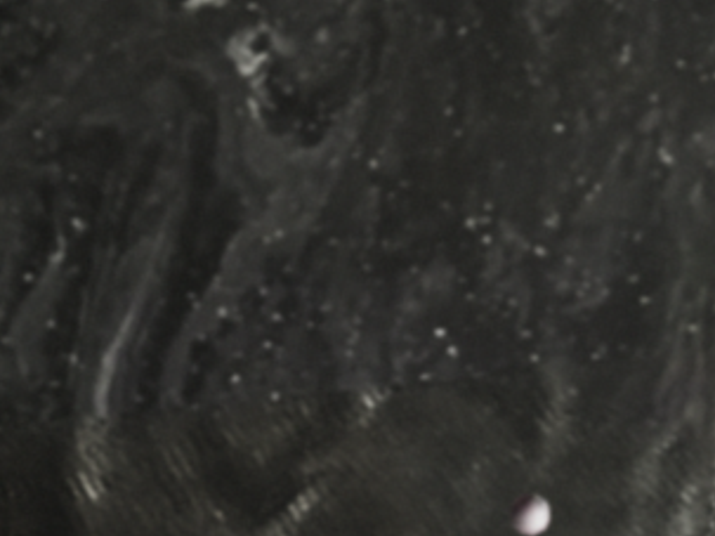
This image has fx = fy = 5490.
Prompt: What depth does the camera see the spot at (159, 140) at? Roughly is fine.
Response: about 5 feet

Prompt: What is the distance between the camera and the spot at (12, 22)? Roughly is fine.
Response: about 5 feet

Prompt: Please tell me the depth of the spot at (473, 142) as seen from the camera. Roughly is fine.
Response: about 5 feet

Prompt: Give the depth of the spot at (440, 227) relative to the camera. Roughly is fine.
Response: about 5 feet

